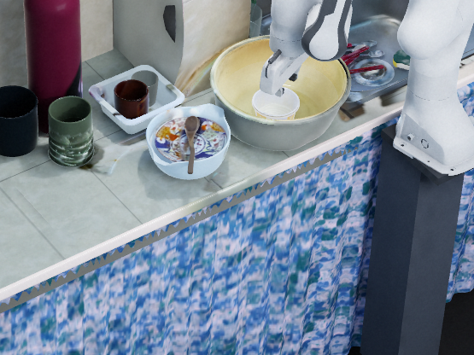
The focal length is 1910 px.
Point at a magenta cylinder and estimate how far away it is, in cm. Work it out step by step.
Position in the image: (50, 40)
Opposite edges: (25, 45), (80, 35)
Size in the image = √((80 − 25)² + (45 − 35)²) = 56 px
Actual size ≈ 12.6 cm
Distance = focal length × actual size ÷ size in the image = 1910 × 12.6 ÷ 56 = 429.8 cm
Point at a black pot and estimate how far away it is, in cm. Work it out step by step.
Position in the image: (18, 129)
Opposite edges: (10, 85), (13, 156)
Size in the image = √((13 − 10)² + (156 − 85)²) = 71 px
Actual size ≈ 16.3 cm
Distance = focal length × actual size ÷ size in the image = 1910 × 16.3 ÷ 71 = 438.5 cm
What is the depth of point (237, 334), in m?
4.66
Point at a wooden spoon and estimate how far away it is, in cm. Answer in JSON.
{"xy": [191, 125], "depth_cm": 433.0}
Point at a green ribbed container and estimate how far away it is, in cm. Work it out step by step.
Position in the image: (73, 134)
Opposite edges: (70, 96), (70, 167)
Size in the image = 167 − 96 = 71 px
Actual size ≈ 15.9 cm
Distance = focal length × actual size ÷ size in the image = 1910 × 15.9 ÷ 71 = 427.7 cm
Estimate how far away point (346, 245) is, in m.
4.72
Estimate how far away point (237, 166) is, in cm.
432.8
